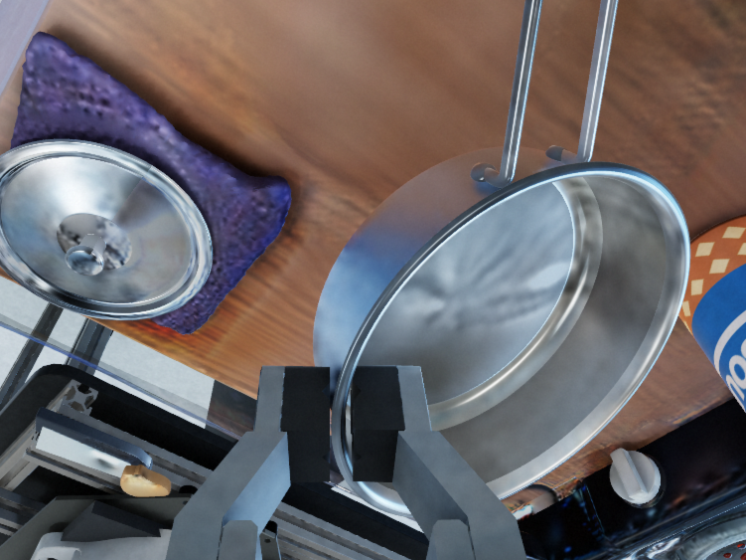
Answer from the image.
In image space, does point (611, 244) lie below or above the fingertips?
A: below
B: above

B

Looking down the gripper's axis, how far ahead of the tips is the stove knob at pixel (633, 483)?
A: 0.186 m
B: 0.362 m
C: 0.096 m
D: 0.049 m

C

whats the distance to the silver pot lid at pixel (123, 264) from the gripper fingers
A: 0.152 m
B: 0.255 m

A

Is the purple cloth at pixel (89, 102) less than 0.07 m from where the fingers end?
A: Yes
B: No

B

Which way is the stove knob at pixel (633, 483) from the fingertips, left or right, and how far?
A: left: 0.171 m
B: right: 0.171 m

B

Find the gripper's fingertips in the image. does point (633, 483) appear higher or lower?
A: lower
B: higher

A

